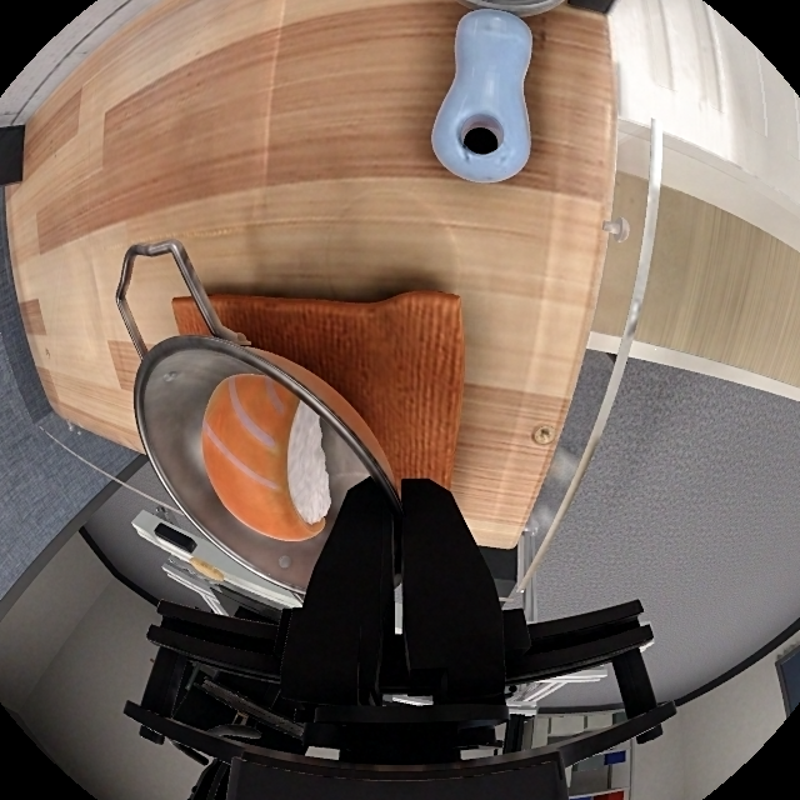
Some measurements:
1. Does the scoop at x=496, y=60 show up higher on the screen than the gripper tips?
Yes.
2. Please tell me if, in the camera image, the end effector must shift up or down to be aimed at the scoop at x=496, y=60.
Up.
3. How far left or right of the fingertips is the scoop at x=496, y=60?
Right 2.0 cm.
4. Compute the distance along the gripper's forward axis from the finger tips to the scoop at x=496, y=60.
About 1.5 cm.
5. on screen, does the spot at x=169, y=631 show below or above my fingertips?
Below.
